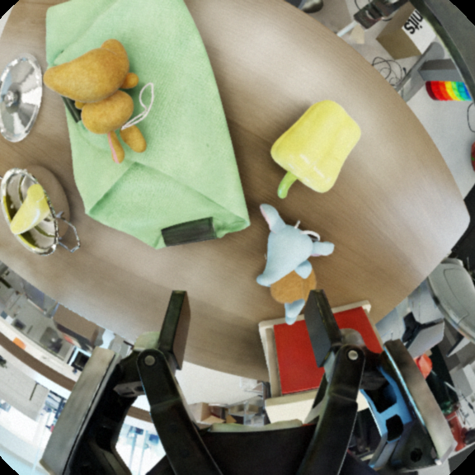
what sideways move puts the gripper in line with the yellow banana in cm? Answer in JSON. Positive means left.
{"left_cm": 23.1}
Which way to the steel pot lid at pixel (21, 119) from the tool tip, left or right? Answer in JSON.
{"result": "left"}
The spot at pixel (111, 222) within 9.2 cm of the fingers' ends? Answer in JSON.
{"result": false}
